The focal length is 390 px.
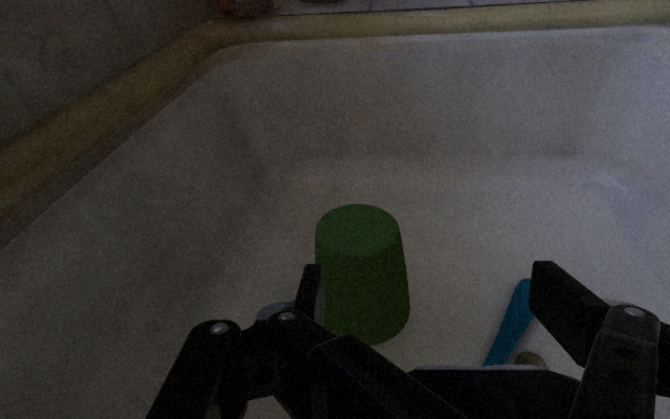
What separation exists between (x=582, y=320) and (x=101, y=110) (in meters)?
0.297

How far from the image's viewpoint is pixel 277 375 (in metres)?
0.109

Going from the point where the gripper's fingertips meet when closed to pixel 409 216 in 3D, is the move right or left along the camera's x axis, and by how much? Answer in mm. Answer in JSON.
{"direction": "right", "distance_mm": 43}

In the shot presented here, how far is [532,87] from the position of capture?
412mm

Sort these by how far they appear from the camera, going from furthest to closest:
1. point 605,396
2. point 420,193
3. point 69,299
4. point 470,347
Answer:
point 420,193, point 470,347, point 69,299, point 605,396

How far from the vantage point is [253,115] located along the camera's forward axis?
447 mm

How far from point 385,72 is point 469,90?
0.305 ft

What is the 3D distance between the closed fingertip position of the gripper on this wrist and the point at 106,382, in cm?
19.8

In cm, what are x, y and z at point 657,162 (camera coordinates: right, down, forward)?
(31.5, -4.5, 37.8)

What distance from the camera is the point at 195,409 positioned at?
0.078m

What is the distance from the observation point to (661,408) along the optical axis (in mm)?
248

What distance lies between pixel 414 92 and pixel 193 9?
0.830 ft

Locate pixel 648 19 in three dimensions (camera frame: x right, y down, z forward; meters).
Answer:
(0.305, -0.185, 0.377)

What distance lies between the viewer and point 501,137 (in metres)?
0.438

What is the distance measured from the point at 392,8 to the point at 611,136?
0.272m

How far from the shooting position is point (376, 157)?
471 millimetres

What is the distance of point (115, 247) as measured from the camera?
0.258 m

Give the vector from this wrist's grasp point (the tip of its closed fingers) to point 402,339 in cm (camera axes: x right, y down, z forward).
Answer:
(1.5, 7.4, 13.2)

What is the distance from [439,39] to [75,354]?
407 millimetres

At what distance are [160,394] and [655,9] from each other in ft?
1.669

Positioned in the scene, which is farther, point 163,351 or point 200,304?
point 200,304

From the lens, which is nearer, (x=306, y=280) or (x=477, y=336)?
(x=306, y=280)

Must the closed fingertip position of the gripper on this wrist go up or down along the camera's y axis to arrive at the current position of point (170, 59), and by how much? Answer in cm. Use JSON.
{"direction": "up", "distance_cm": 16.3}

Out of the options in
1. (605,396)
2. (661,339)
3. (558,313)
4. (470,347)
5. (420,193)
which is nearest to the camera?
(605,396)

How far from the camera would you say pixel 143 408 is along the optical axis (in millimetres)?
250

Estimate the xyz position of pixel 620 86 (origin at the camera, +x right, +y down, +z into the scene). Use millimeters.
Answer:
(293, -126, 398)

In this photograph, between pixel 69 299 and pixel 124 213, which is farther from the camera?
pixel 124 213
